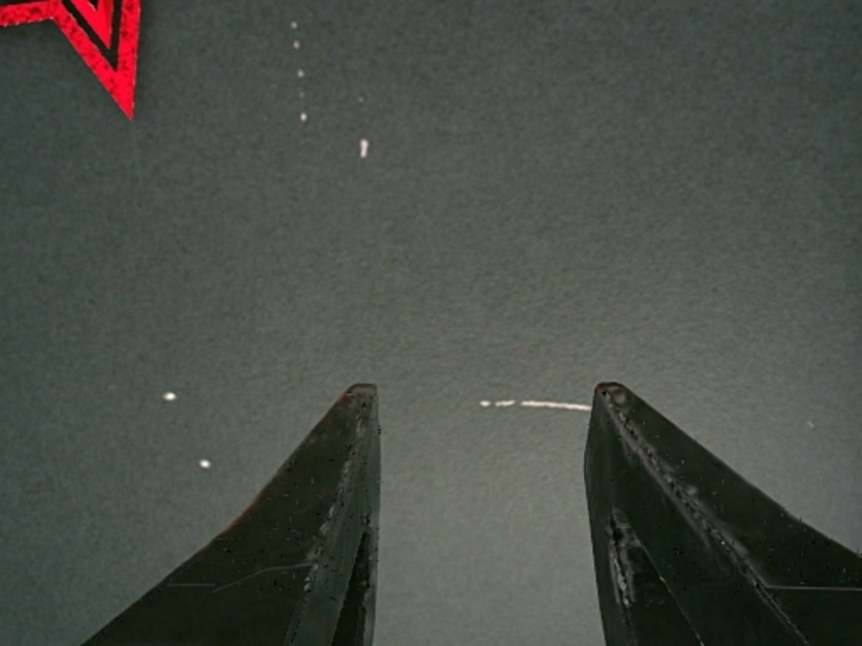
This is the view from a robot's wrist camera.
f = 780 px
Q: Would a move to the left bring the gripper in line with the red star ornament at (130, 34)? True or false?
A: true
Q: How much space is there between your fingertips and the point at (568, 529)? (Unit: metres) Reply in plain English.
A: 0.190 m, roughly.
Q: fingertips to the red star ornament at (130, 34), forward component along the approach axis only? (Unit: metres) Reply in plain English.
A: Close to 0.168 m.
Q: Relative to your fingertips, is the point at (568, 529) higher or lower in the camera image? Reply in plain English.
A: The point at (568, 529) is lower in the camera image.
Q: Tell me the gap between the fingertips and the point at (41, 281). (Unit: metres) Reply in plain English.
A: Something like 0.206 m.
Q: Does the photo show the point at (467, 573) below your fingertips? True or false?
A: True.
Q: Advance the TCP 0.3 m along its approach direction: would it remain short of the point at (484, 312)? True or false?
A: false
